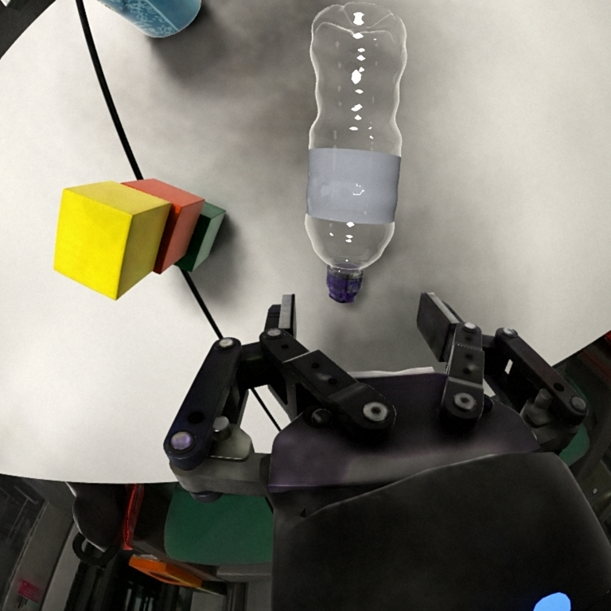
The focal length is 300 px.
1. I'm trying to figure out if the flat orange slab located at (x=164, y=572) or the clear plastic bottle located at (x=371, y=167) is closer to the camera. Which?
The clear plastic bottle.
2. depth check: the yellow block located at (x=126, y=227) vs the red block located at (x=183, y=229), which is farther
The red block.
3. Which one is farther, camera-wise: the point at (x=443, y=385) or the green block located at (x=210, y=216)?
The green block located at (x=210, y=216).
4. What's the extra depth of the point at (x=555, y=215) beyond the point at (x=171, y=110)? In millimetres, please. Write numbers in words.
Forty-two millimetres.
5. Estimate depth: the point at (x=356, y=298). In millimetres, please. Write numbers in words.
Three hundred six millimetres.
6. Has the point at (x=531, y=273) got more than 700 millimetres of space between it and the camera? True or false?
False.
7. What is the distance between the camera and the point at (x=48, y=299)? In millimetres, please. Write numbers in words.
Three hundred millimetres.
